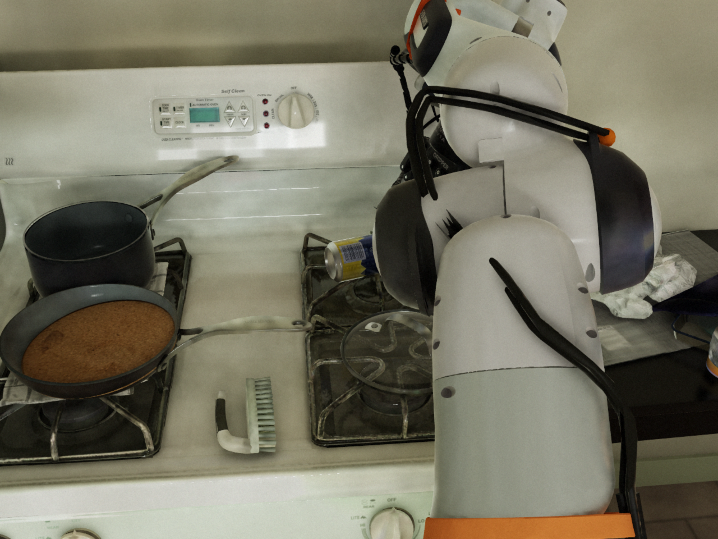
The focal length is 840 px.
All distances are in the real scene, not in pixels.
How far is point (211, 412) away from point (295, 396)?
0.337 feet

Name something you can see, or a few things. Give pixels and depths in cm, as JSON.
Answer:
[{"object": "dark grey saucepan", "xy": [96, 229], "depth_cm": 121.4}, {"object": "scrubbing brush", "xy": [257, 438], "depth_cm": 92.8}, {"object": "grey frying pan", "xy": [13, 343], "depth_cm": 99.7}, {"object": "dark cloth", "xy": [689, 298], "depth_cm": 143.5}, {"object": "grate", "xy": [317, 440], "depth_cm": 95.2}]

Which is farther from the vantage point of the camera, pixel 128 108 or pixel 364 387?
pixel 128 108

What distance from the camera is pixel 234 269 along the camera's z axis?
4.157ft

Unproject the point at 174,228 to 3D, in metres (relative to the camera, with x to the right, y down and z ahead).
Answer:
(-0.297, -0.065, 1.345)

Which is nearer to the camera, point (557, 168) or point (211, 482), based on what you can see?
point (557, 168)

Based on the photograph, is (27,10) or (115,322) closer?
(115,322)

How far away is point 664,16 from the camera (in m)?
1.474

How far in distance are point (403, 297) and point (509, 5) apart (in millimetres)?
526

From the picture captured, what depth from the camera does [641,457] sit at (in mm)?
2074

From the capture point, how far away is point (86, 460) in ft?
3.059

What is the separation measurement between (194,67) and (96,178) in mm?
248

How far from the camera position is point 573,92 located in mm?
1533

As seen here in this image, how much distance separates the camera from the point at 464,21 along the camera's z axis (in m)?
0.788

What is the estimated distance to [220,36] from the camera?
4.634 feet

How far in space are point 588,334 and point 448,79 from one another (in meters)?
0.266

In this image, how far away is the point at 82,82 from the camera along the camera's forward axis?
1.211m

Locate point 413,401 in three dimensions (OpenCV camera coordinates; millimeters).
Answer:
(66, 160, 1014)
